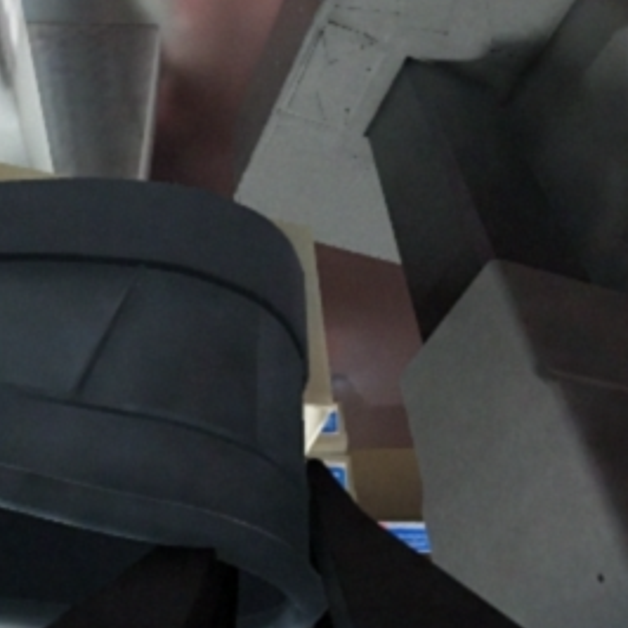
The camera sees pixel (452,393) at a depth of 605 mm.
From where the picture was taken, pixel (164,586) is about 101 mm away.
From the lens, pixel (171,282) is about 139 mm away.
